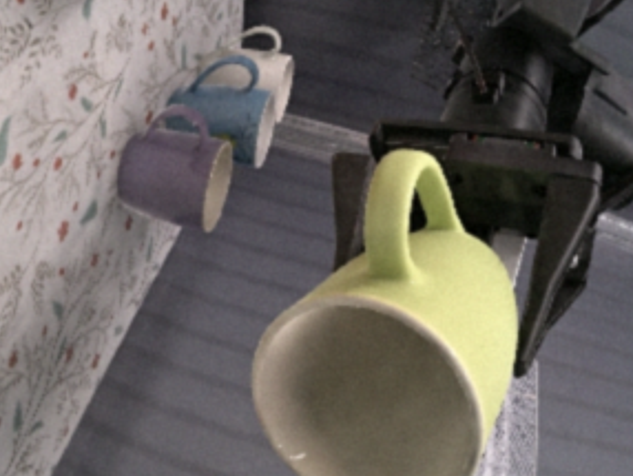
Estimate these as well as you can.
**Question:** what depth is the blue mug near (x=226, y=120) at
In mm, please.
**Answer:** Approx. 579 millimeters

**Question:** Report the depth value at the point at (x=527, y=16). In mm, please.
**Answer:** Approx. 299 millimeters

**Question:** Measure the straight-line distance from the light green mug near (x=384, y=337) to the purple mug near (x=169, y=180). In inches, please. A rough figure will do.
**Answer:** Approx. 12 inches

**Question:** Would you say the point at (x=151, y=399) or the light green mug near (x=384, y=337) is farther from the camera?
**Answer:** The point at (x=151, y=399)

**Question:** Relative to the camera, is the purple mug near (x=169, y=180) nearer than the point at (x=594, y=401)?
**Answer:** Yep

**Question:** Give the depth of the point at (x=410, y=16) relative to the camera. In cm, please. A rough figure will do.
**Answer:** Approx. 85 centimeters

